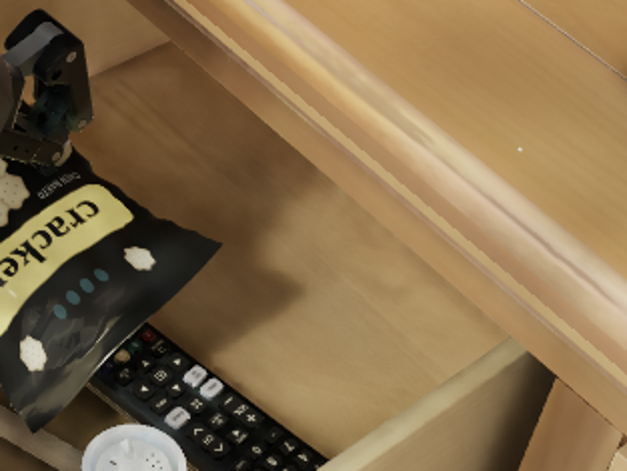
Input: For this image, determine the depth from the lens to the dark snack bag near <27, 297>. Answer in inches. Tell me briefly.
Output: The depth is 28.7 inches.
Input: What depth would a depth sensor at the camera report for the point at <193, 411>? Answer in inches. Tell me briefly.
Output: 29.7 inches or so.
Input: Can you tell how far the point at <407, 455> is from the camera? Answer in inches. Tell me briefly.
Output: It's about 25.9 inches away.
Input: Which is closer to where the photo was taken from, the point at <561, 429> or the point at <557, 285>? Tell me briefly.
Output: The point at <557, 285> is nearer the lens.
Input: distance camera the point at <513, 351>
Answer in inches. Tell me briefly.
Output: Around 26.8 inches.
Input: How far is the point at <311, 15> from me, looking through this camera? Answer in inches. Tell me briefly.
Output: Roughly 23.8 inches from the viewpoint.
